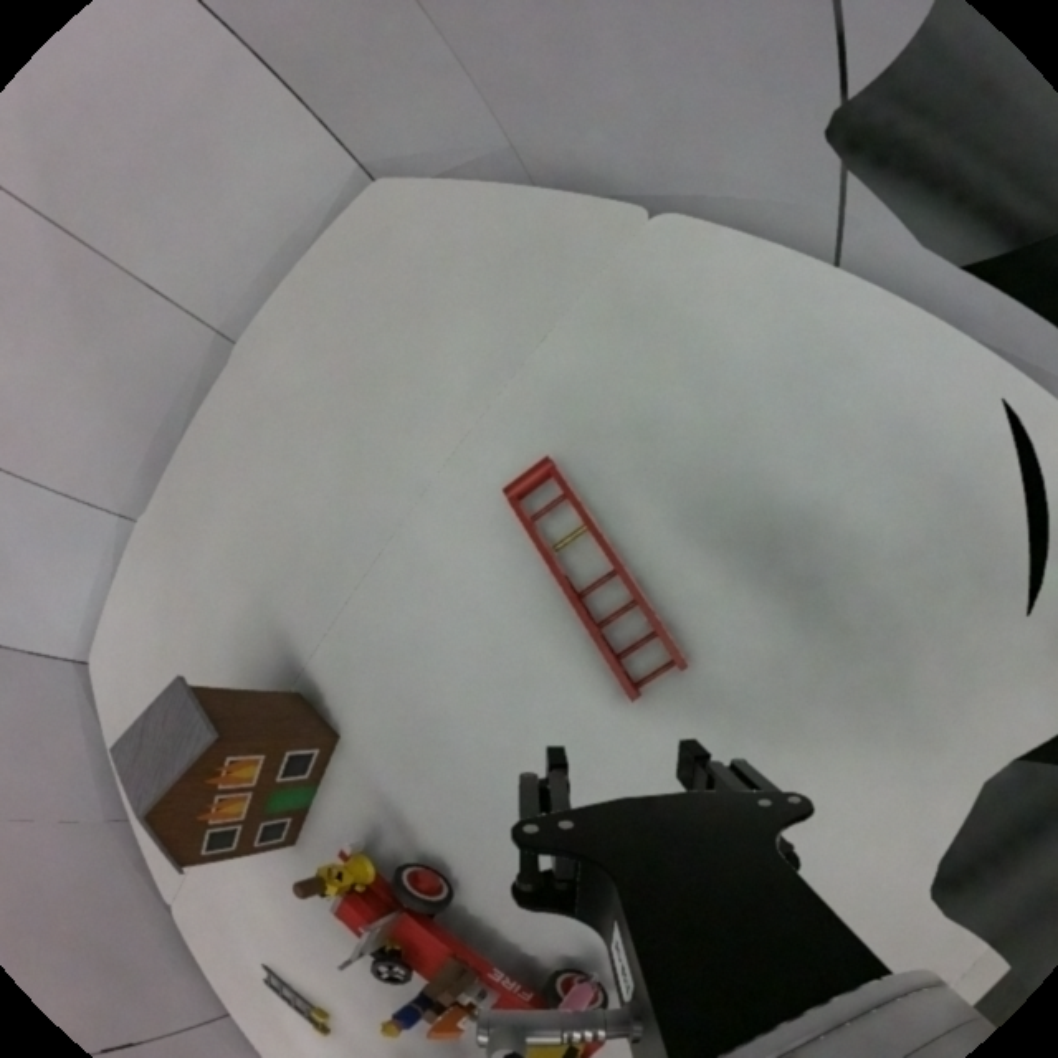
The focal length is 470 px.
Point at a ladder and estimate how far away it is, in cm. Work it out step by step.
Position in the image: (602, 643)
Edges: (565, 594), (619, 560)
Size in pixels = √((619 - 565)² + (594 - 560)²) = 64 px
Actual size ≈ 4.1 cm
Depth = focal length · actual size / size in pixels = 470 · 4.1 / 64 = 30.1 cm
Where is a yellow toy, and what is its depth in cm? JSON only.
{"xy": [305, 886], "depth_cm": 21.0}
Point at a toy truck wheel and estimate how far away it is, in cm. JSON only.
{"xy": [424, 896], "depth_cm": 26.0}
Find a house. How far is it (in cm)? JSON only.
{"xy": [230, 782], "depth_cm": 27.5}
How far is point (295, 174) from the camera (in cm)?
58.5
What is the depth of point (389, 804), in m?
0.333
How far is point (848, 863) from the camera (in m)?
0.193
